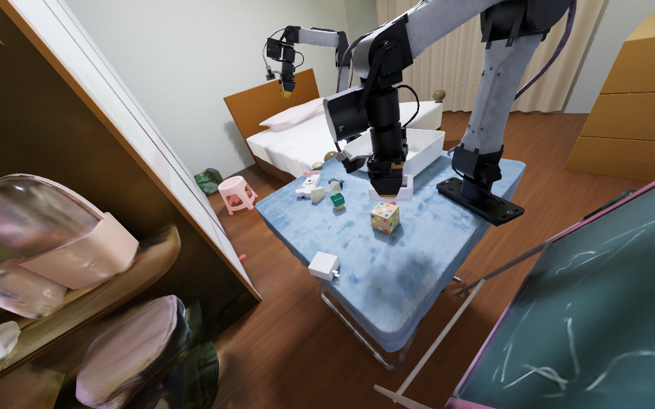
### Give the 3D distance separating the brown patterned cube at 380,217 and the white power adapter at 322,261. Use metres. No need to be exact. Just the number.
0.18

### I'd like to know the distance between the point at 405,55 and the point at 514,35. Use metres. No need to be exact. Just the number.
0.19

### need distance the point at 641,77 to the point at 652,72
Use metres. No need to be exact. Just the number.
0.03

